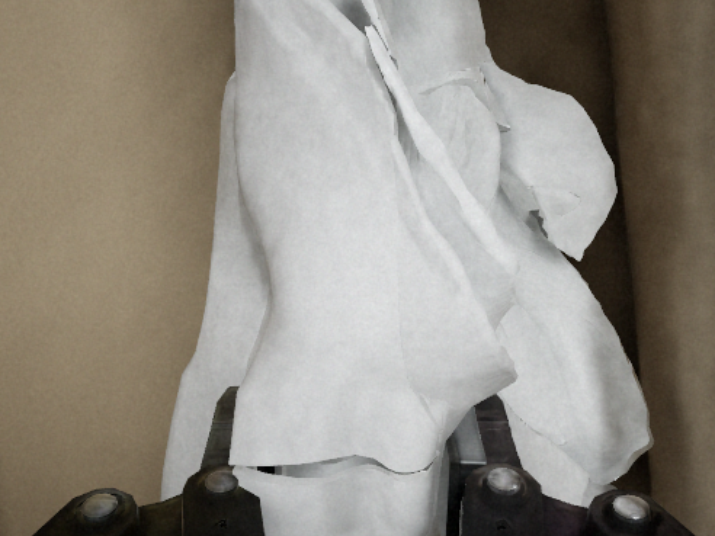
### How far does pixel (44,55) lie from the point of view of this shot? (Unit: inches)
It's roughly 9.6 inches from the lens.

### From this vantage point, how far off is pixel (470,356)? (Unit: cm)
Around 13.1 centimetres.

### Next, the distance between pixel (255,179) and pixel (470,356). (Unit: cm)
Straight line: 4.8 centimetres.

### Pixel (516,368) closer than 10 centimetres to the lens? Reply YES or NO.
NO

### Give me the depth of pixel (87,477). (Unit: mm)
About 245 millimetres.

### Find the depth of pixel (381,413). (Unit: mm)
130 millimetres, roughly.

